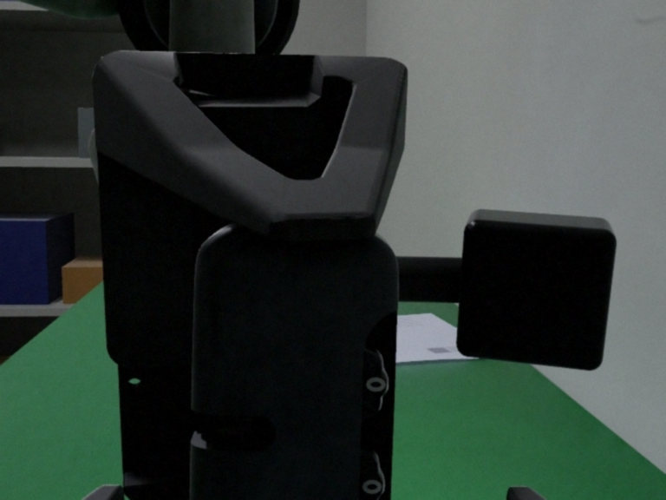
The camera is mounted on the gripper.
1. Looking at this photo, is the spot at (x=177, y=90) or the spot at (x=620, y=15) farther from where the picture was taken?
The spot at (x=620, y=15).
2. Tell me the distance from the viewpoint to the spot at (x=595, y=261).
21.9 cm.
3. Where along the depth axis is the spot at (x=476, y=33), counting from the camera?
135.4 cm.
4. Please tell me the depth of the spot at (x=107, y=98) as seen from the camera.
15.7 cm.
